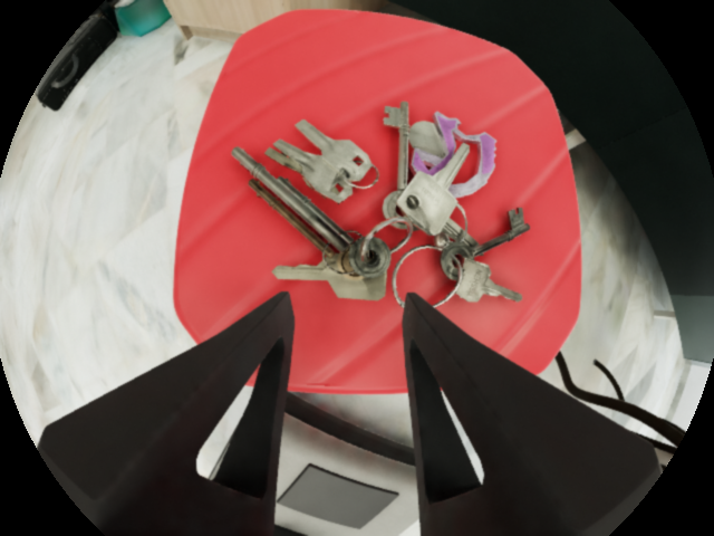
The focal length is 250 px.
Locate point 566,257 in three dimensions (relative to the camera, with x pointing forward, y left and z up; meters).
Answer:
(0.136, -0.147, 0.007)

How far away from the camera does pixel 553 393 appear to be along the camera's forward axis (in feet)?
0.085

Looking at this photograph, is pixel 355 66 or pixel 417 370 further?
pixel 355 66

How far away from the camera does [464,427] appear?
3.3cm

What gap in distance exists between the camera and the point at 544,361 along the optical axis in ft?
0.432

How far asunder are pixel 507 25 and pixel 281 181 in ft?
1.993

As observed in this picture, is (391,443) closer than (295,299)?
No

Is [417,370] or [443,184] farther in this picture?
[443,184]

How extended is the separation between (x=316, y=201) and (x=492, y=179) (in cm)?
10.4

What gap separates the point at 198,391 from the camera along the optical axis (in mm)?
29

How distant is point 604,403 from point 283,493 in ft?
2.092

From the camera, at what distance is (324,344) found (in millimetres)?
120

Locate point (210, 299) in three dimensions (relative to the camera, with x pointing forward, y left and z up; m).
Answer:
(0.116, 0.076, -0.016)

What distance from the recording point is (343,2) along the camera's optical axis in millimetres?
448

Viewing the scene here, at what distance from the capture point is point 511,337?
5.13 inches

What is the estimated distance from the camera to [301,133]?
0.119 meters

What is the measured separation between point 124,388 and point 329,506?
54.9 centimetres
